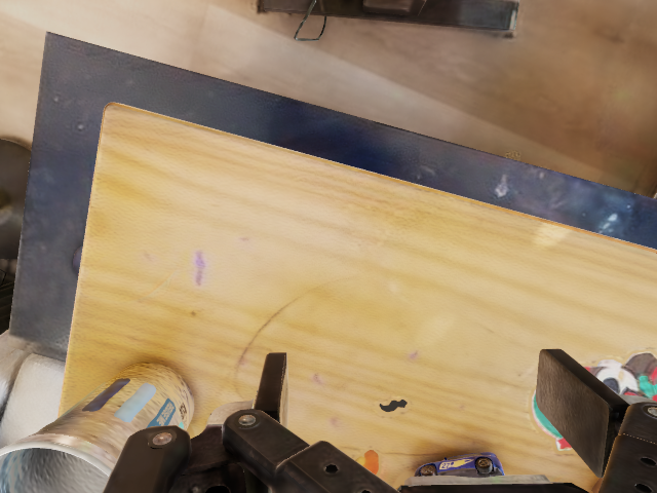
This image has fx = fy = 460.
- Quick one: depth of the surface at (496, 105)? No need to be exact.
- 118 centimetres
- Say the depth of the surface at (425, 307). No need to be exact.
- 33 centimetres
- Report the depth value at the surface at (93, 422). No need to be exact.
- 26 centimetres
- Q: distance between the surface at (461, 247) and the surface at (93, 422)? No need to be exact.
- 26 centimetres
